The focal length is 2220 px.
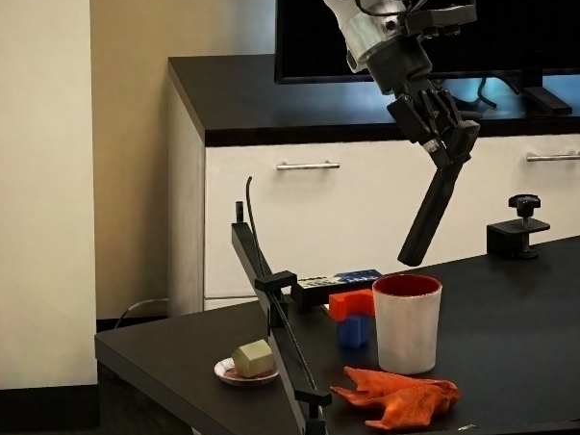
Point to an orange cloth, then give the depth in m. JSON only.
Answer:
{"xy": [415, 396], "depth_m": 2.734}

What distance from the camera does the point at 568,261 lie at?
3.324 m

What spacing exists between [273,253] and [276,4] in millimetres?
514

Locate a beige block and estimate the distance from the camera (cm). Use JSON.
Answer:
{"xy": [255, 361], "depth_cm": 285.7}

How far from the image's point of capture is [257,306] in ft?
10.334

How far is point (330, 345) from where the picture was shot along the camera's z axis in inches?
117.84

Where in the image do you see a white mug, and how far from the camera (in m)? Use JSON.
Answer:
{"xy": [416, 342], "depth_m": 2.868}

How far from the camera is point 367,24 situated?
111.62 inches

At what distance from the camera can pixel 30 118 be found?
15.029 ft

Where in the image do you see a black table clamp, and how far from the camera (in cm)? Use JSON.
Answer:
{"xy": [516, 238], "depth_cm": 338.7}

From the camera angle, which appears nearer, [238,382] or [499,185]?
[238,382]

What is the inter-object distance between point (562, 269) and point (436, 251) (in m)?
1.296

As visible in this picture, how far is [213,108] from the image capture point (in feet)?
14.993

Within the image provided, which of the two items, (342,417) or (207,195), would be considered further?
(207,195)

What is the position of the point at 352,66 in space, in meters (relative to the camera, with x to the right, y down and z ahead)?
(0.082, -0.198, 2.929)

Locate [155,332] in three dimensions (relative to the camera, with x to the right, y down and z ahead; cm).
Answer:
(-18.5, 15.8, 305.3)

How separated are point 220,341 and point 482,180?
162.4 cm

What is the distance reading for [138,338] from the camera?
9.949 ft

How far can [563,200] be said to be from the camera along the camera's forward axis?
15.063 ft

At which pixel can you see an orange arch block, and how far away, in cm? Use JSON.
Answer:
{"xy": [343, 303], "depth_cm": 296.0}

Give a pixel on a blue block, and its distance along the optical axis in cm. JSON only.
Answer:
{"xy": [346, 336], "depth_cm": 298.6}

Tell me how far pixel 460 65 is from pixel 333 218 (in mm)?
447
